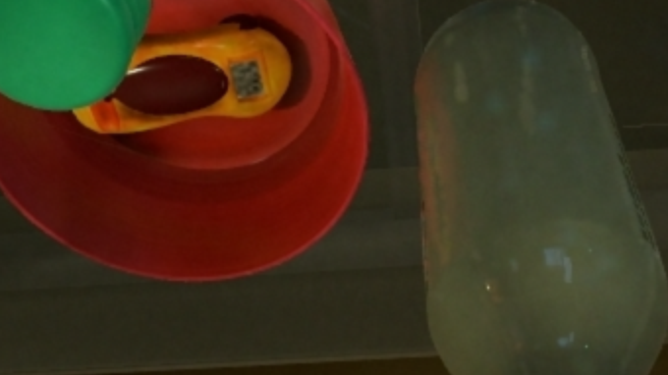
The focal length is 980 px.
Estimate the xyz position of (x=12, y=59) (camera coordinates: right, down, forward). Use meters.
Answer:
(-0.047, -0.019, 0.146)

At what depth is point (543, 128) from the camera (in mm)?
206

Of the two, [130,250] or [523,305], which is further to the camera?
[130,250]

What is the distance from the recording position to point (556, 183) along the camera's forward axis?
7.49 inches

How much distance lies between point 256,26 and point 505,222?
152 millimetres

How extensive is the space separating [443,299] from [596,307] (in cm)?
3.0

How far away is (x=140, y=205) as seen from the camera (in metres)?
0.345

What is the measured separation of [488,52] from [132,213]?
0.512 feet

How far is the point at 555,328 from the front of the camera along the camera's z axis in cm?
17.2

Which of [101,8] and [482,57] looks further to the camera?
[482,57]

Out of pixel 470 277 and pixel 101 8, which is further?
pixel 470 277

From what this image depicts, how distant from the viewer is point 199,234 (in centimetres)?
34.1

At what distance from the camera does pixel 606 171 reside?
0.198m

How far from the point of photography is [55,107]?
0.151 meters

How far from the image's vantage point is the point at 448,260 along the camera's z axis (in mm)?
190

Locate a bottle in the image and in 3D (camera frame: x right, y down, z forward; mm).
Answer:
[553,203], at (42, 3, 186)

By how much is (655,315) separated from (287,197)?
0.175m

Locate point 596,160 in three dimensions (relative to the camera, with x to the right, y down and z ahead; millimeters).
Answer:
(54, -6, 200)
